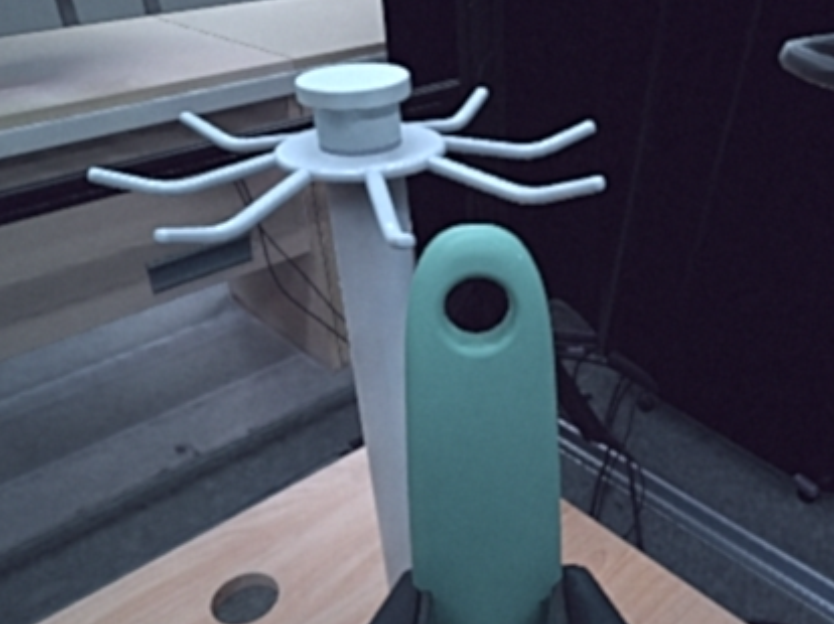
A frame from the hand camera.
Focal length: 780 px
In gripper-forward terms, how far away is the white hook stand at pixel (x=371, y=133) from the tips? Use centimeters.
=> 10.5
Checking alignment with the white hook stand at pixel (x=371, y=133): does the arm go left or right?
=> left
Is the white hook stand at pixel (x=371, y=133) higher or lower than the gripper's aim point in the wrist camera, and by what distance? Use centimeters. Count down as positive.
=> -3.6
